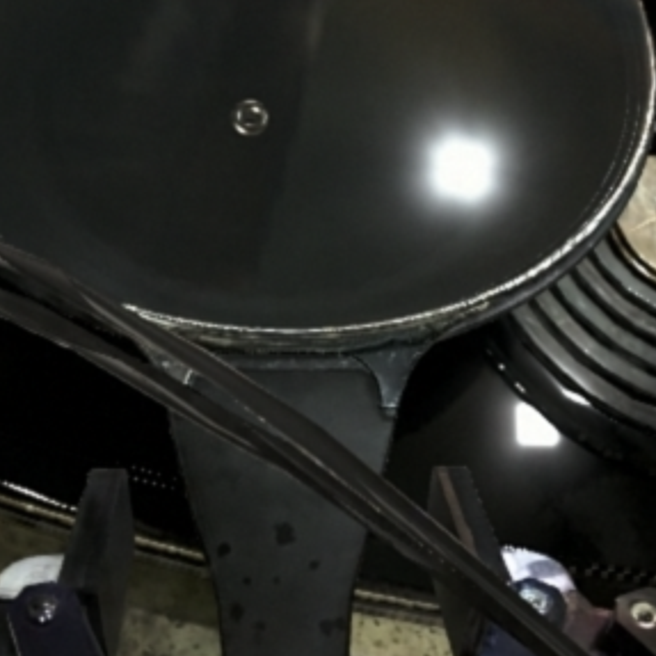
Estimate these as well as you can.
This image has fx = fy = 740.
What's the range from the camera to the spot at pixel x=42, y=389?
Options: 4.4 inches | 19.8 inches | 9.4 inches | 41.9 inches
=> 9.4 inches
How far off is the spot at pixel x=424, y=341 from whoever took this picture?
Options: 7.2 inches | 4.2 inches
=> 7.2 inches
Measured from the camera, is the spot at pixel x=600, y=424 farther than the spot at pixel x=229, y=339?
Options: Yes | No
=> Yes
Taking the spot at pixel x=229, y=485 as the reference, how far behind it is the spot at pixel x=417, y=478 in depth?
Options: 9.1 inches | 4.3 inches | 6.3 inches | 3.0 inches
=> 3.0 inches
